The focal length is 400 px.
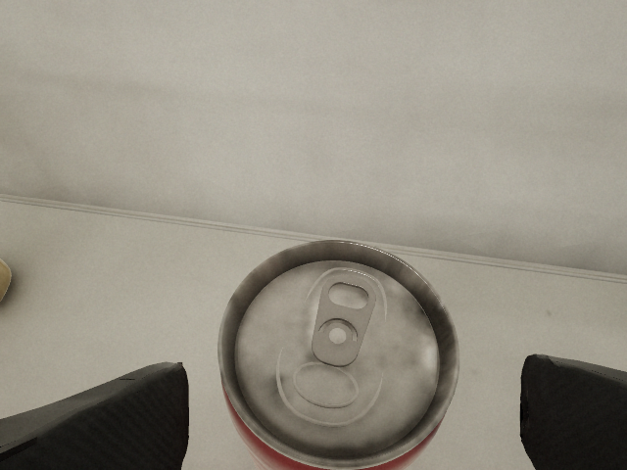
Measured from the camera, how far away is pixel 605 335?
254mm

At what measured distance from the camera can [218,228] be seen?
1.007 ft

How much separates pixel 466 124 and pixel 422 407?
0.17m

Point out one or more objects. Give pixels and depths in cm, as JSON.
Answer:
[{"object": "soda can", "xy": [330, 361], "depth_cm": 8.9}]

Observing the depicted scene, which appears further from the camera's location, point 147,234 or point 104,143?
point 147,234

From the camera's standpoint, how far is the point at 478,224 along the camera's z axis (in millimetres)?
265

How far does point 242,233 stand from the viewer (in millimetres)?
304

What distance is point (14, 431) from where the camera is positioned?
0.05 m

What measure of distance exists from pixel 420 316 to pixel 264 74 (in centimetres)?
15.9

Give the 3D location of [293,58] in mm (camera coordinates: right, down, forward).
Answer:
(-10, -88, 199)

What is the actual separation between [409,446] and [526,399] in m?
0.03

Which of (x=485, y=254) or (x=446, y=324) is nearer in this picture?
(x=446, y=324)

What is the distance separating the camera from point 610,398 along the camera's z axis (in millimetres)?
68

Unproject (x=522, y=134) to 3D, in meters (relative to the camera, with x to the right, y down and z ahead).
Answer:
(0.110, -0.053, 0.210)

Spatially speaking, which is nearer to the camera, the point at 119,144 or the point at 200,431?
the point at 200,431

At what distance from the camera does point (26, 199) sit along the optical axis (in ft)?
1.06

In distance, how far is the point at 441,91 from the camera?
7.85 inches

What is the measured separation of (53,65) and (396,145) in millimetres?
197
